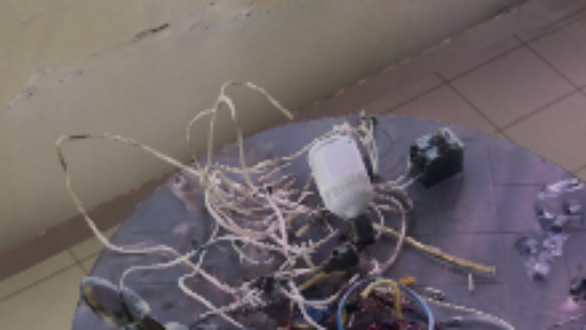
Camera distance of the black box near (427,158)?
Options: 11.6 feet | 17.5 feet | 7.7 feet | 5.1 feet
7.7 feet
Camera distance of the spot at pixel (531,179)?
Options: 7.9 feet | 5.3 feet
7.9 feet
Camera distance of the spot at pixel (363,328)?
Options: 4.8 feet | 10.8 feet | 7.2 feet
7.2 feet
Camera distance of the spot at pixel (526,278)?
Options: 2.0 feet | 3.1 feet | 4.8 feet | 7.4 feet
7.4 feet
